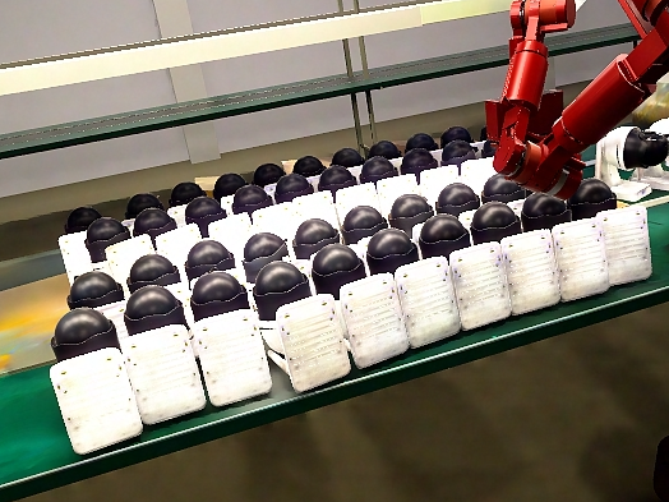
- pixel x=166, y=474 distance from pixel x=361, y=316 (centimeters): 134.7
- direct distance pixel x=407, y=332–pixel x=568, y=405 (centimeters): 124.5
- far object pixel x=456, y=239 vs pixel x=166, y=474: pixel x=166, y=474
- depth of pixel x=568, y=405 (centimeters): 210.4
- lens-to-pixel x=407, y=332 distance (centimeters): 108.4
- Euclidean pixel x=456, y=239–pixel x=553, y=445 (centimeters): 104.0
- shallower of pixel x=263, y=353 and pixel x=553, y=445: pixel x=263, y=353
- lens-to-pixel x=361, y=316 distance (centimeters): 105.1
